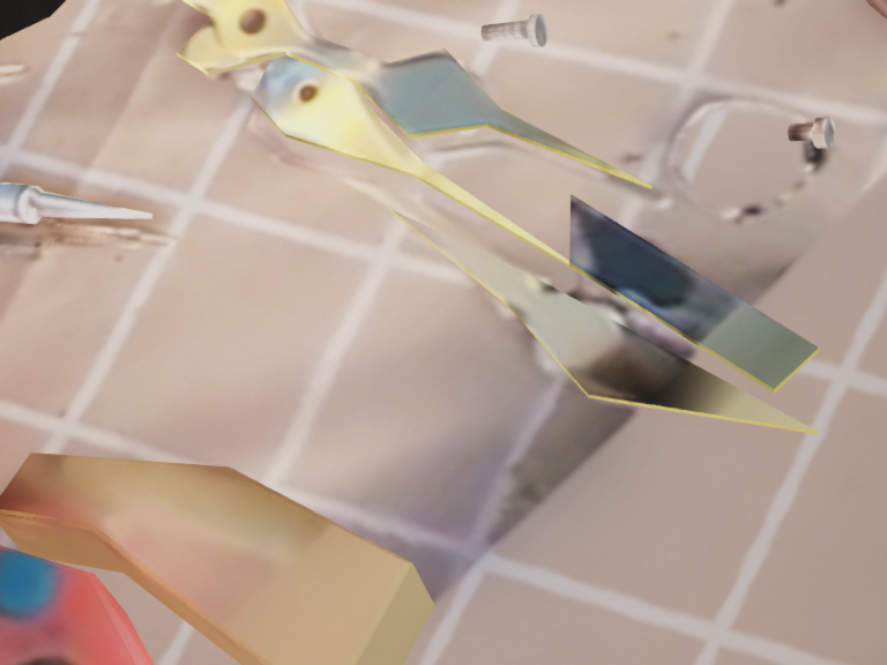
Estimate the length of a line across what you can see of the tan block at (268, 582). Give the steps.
Actual size ~ 7.3 cm
Edges: (26, 458), (408, 654)
Size in the image = sqrt((408 - 26)**2 + (654 - 458)**2) = 429 px
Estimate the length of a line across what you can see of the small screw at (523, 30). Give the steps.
Actual size ~ 1.2 cm
Edges: (481, 30), (547, 30)
Size in the image = 547 - 481 = 66 px
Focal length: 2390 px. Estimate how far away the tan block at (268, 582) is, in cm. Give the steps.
Distance = focal length * actual size / size in the image = 2390 * 7.3 / 429 = 40.7 cm
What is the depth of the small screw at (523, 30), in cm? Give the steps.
Distance = focal length * actual size / size in the image = 2390 * 1.2 / 66 = 43.5 cm
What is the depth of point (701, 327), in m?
0.401
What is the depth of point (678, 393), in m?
0.398
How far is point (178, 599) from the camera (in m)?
0.382
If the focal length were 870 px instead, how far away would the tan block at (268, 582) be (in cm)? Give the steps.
Distance = focal length * actual size / size in the image = 870 * 7.3 / 429 = 14.8 cm
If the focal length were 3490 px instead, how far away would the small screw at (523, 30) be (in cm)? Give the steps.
Distance = focal length * actual size / size in the image = 3490 * 1.2 / 66 = 63.5 cm
